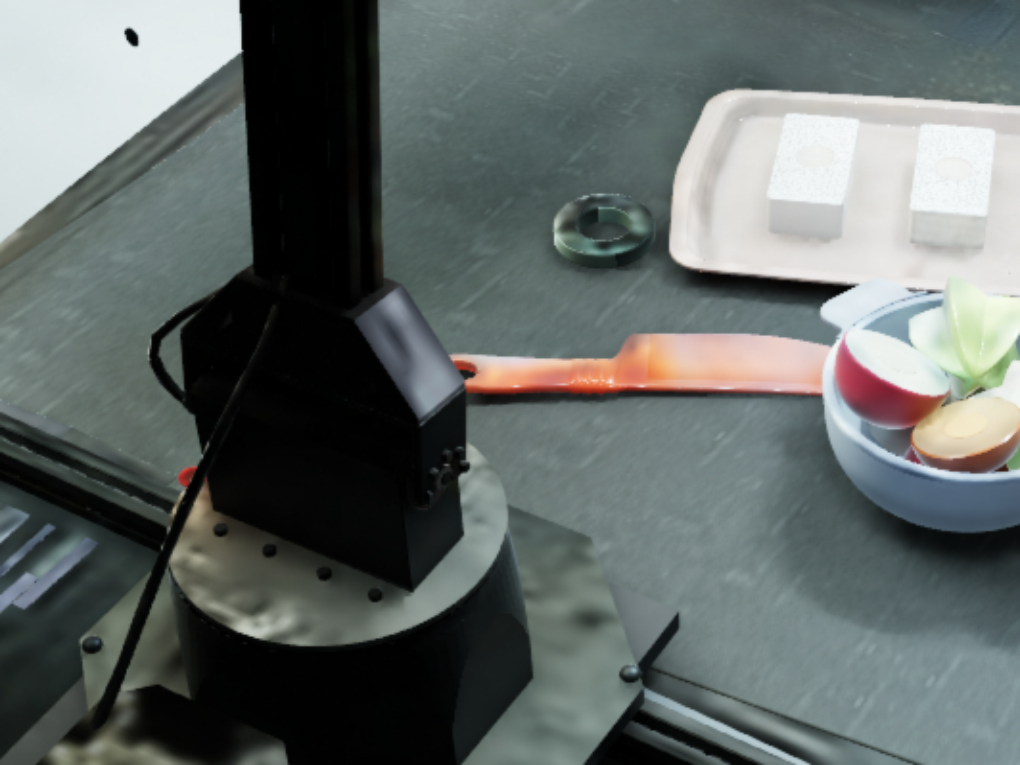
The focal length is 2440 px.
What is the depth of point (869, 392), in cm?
98.7
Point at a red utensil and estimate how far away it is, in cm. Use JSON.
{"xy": [760, 363], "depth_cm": 109.8}
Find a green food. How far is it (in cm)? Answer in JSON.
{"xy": [980, 338], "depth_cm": 102.0}
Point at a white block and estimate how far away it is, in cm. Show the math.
Pixel: (815, 171)
Endpoints: (772, 168), (853, 184)
Span in pixels = sqrt((853 - 772)**2 + (184 - 168)**2) = 83 px
Real span ~ 4.1 cm
Depth = focal length * real span / span in pixels = 2440 * 4.1 / 83 = 120.5 cm
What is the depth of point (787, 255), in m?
1.16
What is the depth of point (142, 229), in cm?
118.3
